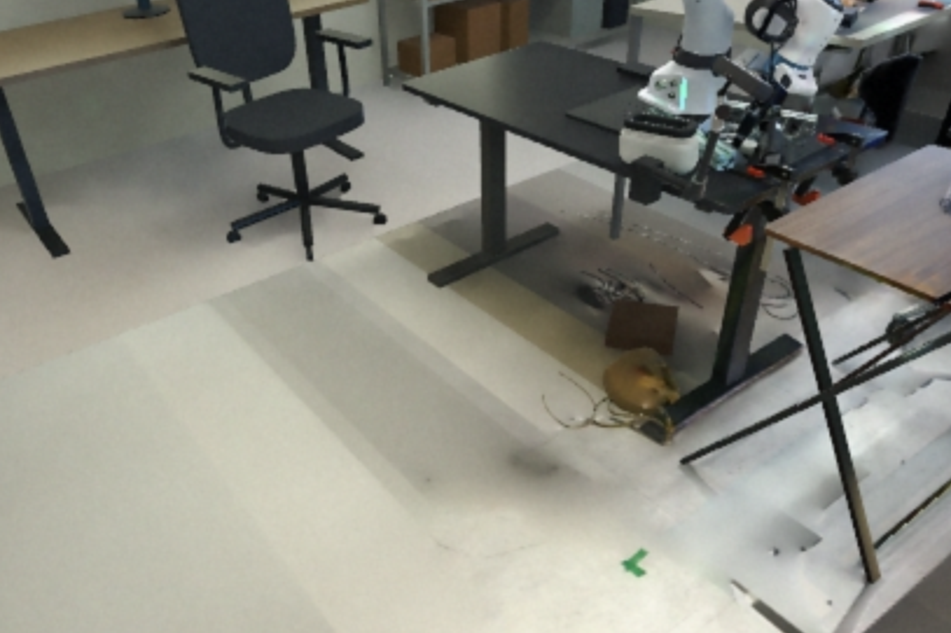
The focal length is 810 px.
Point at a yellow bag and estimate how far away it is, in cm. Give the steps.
Location: (643, 377)
Opposite edges: (602, 382), (678, 399)
Span in the image = sqrt((678 - 602)^2 + (399 - 382)^2) = 78 px
Actual span ≈ 21.0 cm
Distance = focal length * actual span / span in the image = 810 * 21.0 / 78 = 218.1 cm
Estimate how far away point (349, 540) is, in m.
1.952
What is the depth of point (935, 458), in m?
2.045
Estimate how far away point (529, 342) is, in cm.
256.1
